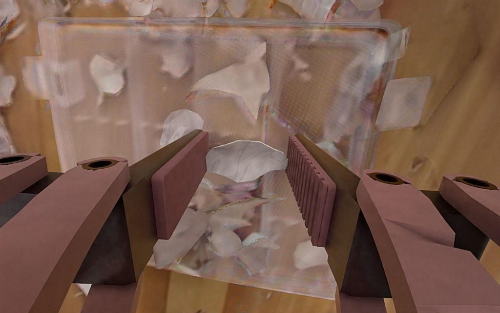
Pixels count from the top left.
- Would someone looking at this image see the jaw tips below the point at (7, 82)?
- Yes.
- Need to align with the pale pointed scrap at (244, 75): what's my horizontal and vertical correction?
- 2 mm to the left and 37 mm up, then it's aligned.
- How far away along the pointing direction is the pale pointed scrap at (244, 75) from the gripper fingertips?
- It's 14 mm.
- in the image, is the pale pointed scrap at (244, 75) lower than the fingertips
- No.
